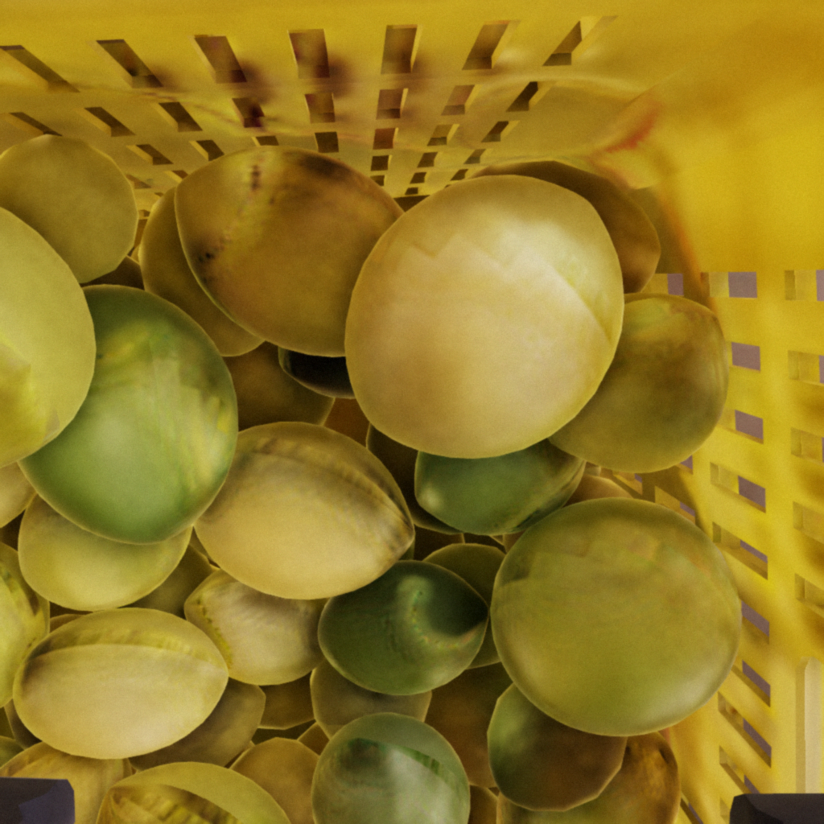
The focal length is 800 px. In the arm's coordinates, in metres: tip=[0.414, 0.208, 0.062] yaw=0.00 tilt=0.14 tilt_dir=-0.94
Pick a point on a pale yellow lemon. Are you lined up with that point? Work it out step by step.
Pale yellow lemon: at (177, 679)
Going straight down, the gripper lands at: (373, 513)
Gap right in the picture ≈ -0.052 m
Gap up in the picture ≈ -0.046 m
Picture right, in the arm's axes = (cos(yaw), sin(yaw)) = (cos(0.00), sin(0.00)) = (1.000, 0.000)
Picture up, in the arm's axes = (-sin(yaw), cos(yaw)) = (0.000, 1.000)
Move = gap right × picture right + gap up × picture up = -0.052 × (1.000, 0.000) + (-0.046) × (0.000, 1.000) = (-0.052, -0.046) m
Target = tip + move = (0.414, 0.208) + (-0.052, -0.046) = (0.362, 0.162) m
Distance to move = √((-0.052)² + (-0.046)²) = 0.069 m
Lined up (within 0.02 m)? 0.069 ≥ 0.02, so no
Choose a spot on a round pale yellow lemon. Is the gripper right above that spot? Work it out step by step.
Round pale yellow lemon: at (521, 323)
Going straight down, the gripper lands at: (373, 513)
Gap right in the picture ≈ 0.024 m
Gap up in the picture ≈ 0.053 m
Picture right, in the arm's axes = (cos(yaw), sin(yaw)) = (cos(0.00), sin(0.00)) = (1.000, 0.000)
Picture up, in the arm's axes = (-sin(yaw), cos(yaw)) = (0.000, 1.000)
Move = gap right × picture right + gap up × picture up = 0.024 × (1.000, 0.000) + 0.053 × (0.000, 1.000) = (0.024, 0.053) m
Target = tip + move = (0.414, 0.208) + (0.024, 0.053) = (0.438, 0.261) m
Distance to move = √(0.024² + 0.053²) = 0.058 m
Lined up (within 0.02 m)? 0.058 ≥ 0.02, so no
